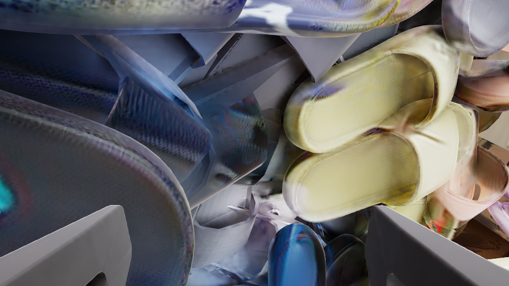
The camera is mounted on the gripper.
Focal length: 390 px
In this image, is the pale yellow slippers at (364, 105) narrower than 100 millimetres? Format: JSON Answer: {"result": false}
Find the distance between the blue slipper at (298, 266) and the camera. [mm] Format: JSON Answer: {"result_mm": 419}
